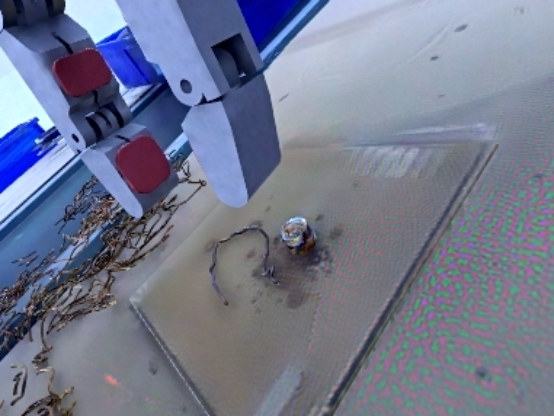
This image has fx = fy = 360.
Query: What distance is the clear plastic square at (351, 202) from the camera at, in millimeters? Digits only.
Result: 208
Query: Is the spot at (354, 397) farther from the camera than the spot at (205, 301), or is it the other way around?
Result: spot at (205, 301)
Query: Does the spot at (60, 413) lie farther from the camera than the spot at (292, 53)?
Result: no
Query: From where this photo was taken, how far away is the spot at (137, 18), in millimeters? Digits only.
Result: 119
